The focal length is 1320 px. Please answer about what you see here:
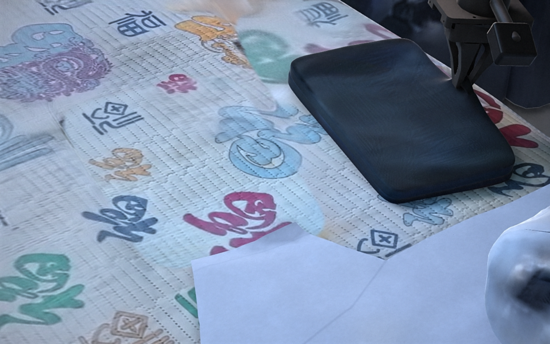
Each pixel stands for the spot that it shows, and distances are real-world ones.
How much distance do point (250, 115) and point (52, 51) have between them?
0.266 m

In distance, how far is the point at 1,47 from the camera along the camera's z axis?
1586 millimetres

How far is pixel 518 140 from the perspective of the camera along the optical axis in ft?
4.887

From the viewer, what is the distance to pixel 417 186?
1377 mm

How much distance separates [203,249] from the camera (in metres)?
1.304

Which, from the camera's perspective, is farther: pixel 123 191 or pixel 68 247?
pixel 123 191

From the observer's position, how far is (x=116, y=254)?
127.7 centimetres

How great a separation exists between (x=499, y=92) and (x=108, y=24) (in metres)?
0.885

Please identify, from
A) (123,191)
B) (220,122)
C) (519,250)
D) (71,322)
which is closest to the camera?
(519,250)

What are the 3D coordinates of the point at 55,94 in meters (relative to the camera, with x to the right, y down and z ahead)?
(-0.249, -0.088, 1.505)

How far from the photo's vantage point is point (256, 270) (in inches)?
49.66

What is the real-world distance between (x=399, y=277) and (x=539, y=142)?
12.31 inches

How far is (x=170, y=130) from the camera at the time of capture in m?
1.461

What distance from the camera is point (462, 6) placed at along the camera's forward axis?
4.679 feet

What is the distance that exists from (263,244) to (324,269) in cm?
6.9

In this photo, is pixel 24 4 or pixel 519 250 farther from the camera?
pixel 24 4

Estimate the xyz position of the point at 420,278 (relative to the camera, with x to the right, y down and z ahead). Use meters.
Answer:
(0.140, 0.103, 1.277)
